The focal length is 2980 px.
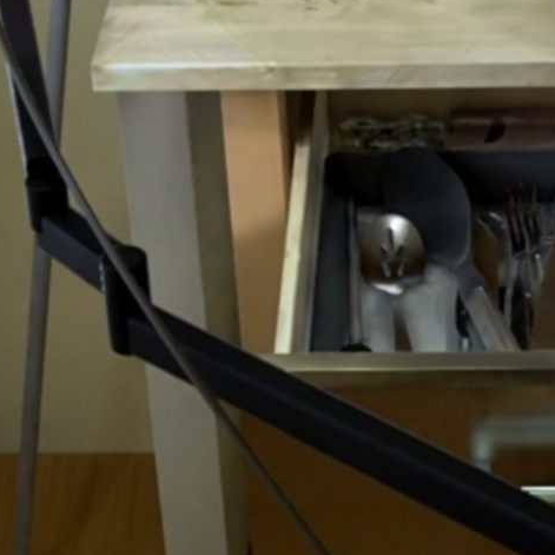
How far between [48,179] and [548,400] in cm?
57.2

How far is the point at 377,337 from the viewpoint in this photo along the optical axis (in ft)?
7.444

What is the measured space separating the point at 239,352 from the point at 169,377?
1.437 m

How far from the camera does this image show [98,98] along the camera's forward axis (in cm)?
308.2

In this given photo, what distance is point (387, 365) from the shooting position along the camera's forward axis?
1990 millimetres

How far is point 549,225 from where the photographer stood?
236.8 cm

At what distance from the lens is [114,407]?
330.9 cm

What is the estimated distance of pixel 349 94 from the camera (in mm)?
2506

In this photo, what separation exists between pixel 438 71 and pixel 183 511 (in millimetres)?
870

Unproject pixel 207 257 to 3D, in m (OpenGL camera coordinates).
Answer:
(-0.067, 0.019, -2.858)

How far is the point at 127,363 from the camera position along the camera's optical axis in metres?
3.273

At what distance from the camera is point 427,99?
2.503 metres

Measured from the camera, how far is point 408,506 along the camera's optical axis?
205.6 centimetres

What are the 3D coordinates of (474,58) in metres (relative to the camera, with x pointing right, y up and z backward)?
(0.148, 0.165, -2.245)

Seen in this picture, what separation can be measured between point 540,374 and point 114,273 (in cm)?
56.4

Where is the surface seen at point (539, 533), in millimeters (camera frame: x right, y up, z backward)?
(118, -115, -1339)
